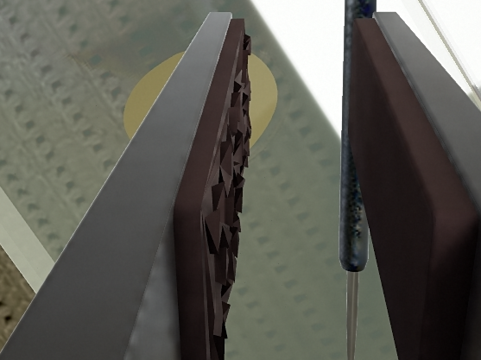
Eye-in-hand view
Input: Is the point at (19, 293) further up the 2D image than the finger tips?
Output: No.
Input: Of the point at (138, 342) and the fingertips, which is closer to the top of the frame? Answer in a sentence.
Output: The fingertips are nearer the top of the frame than the point at (138, 342).
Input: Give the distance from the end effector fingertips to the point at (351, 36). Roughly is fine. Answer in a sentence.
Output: From the end effector fingertips to the point at (351, 36) it is 2 centimetres.
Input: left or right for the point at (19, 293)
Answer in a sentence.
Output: To reach the point at (19, 293), the hand has to go left.
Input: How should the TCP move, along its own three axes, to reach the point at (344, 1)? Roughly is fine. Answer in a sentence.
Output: In the tool frame, the point at (344, 1) is offset from the fingertips by 1 centimetre to the right, 1 centimetre up and 2 centimetres forward.
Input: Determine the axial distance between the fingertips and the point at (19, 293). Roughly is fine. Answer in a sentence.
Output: The fingertips would come level with the point at (19, 293) after a forward move of 2 centimetres.
